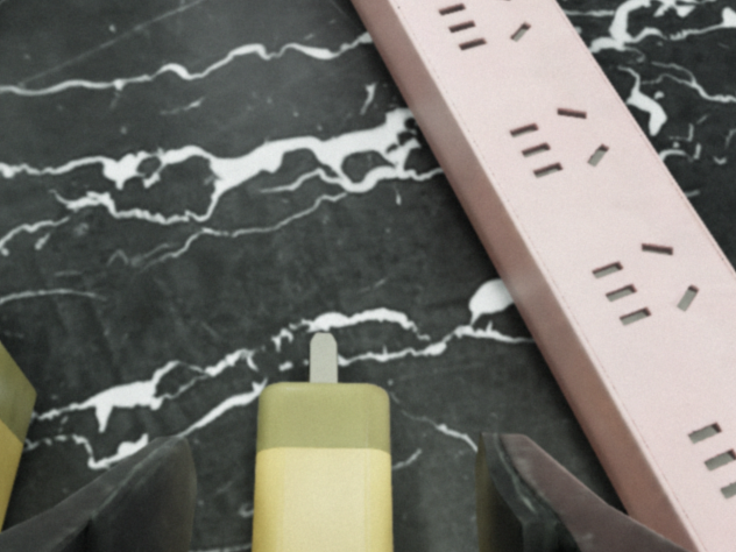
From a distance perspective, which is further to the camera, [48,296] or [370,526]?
[48,296]

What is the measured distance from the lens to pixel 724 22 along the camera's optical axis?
287 mm

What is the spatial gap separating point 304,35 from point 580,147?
0.09 m

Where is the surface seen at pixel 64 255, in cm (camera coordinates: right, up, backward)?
(-7.8, 0.5, -23.1)

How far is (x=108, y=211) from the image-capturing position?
238 mm

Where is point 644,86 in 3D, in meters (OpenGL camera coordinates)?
(0.084, 0.057, -0.272)

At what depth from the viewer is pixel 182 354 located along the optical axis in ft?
0.72

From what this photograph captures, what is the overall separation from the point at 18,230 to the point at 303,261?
0.07 metres

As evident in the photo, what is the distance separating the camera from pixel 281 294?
0.23 m

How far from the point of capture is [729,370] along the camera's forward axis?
20.0 centimetres

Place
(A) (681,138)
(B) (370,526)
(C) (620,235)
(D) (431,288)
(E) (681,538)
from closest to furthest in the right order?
1. (B) (370,526)
2. (E) (681,538)
3. (C) (620,235)
4. (D) (431,288)
5. (A) (681,138)

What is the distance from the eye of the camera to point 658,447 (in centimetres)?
19.0

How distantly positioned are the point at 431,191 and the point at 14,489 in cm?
12.9

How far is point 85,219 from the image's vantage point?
23.6cm

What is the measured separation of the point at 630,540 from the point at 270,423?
9.2 centimetres

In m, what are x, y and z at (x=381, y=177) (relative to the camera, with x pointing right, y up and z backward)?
(0.004, 0.027, -0.249)

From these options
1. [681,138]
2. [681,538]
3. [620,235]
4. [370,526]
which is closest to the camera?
[370,526]

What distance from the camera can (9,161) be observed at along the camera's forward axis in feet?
0.79

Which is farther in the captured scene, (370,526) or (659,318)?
(659,318)

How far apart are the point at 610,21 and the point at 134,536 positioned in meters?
0.23

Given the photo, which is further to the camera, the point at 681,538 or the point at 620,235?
the point at 620,235

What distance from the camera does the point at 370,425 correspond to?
0.571 feet

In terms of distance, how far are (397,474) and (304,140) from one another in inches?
3.85
